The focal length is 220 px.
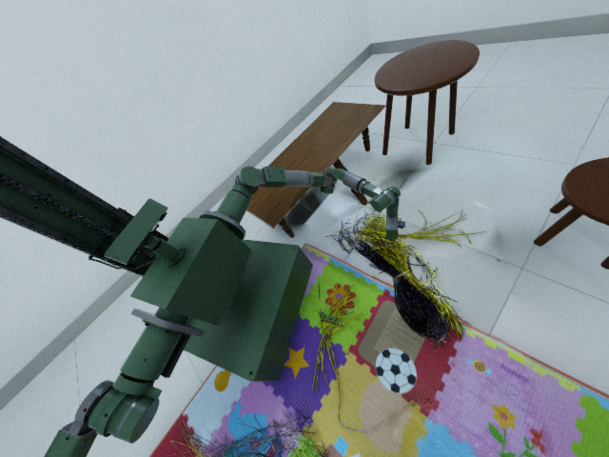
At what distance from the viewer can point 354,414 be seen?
2.476 feet

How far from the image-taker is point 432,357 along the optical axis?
0.77m

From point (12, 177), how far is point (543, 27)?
2.80 m

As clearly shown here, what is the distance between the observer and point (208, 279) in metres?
0.64

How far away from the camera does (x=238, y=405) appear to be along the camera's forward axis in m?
0.90

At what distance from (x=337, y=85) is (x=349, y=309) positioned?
7.116ft

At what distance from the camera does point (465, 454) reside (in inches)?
24.53

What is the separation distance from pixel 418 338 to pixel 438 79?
3.485 feet

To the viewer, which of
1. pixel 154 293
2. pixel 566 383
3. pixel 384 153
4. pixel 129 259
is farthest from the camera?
pixel 384 153

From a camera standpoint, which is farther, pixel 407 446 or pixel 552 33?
pixel 552 33

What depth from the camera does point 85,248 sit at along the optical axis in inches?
22.55

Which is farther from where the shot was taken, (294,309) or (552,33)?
(552,33)

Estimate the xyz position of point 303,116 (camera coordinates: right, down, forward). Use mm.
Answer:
(-13, -1050, 2029)

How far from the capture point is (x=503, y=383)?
2.213ft

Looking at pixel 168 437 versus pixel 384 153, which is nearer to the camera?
pixel 168 437

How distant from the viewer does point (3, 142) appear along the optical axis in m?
0.45

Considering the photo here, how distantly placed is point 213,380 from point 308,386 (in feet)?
1.51

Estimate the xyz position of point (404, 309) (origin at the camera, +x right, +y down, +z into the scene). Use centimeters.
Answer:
(37.4, 30.3, 80.5)

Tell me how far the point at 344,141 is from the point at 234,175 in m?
1.00

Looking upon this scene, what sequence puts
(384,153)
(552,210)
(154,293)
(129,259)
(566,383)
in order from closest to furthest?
(129,259) < (154,293) < (566,383) < (552,210) < (384,153)

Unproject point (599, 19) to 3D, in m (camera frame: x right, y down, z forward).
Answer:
(1.804, -1.280, 1.324)

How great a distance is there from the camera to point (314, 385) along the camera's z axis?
843 millimetres

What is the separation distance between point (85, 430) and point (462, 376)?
105.0cm
